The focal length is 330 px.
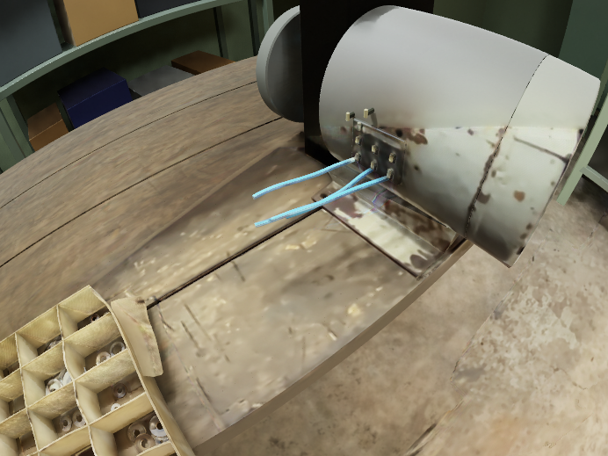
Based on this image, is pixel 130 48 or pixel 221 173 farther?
pixel 130 48

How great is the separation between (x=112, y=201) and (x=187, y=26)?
1.24 m

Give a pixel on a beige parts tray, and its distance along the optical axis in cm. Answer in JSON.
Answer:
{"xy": [14, 408], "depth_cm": 21.0}

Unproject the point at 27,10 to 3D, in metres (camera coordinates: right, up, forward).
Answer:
(-0.793, 0.613, 0.538)

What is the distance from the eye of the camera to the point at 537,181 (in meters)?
0.19

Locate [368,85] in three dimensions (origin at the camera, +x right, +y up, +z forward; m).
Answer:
(0.057, 0.126, 0.266)

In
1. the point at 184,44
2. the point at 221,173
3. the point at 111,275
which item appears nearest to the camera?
the point at 111,275

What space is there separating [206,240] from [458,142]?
0.28 meters

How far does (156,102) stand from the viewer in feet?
2.07

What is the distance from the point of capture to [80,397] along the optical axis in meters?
0.20

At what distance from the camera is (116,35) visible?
2.446 feet

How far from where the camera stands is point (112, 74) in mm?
959

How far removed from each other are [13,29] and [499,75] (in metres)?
1.13

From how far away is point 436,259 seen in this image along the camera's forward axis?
0.32 meters

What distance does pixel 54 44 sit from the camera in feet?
2.18

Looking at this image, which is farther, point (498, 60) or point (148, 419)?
point (148, 419)

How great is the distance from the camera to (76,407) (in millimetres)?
224

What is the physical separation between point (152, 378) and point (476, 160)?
1.061 ft
